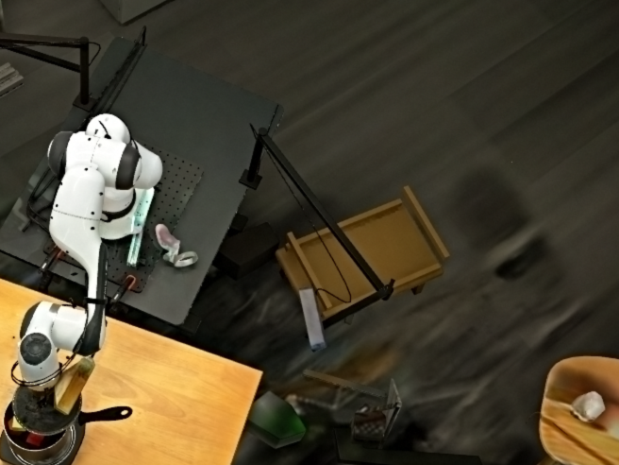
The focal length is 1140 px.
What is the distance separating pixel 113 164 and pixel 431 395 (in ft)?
6.061

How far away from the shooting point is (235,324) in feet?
13.363

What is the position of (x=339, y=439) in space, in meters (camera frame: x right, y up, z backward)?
(0.101, -0.702, -3.904)

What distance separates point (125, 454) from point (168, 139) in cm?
98.6

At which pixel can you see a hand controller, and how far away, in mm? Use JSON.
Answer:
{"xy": [170, 241], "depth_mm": 3307}

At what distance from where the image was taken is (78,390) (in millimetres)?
2677

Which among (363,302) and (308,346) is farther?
(308,346)

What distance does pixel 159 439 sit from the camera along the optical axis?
3095 millimetres

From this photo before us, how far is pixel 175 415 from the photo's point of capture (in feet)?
10.277

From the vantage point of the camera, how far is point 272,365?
402.8cm

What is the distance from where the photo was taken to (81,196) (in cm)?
255.7

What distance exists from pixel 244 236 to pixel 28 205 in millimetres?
975

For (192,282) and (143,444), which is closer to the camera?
(143,444)

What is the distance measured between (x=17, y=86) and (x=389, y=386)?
179.5 cm

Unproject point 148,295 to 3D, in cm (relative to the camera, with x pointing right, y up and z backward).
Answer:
(-46.0, -17.9, -327.5)

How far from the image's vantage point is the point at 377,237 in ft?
13.499

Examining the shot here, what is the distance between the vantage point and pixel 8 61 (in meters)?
4.396

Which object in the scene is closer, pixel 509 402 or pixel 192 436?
pixel 192 436
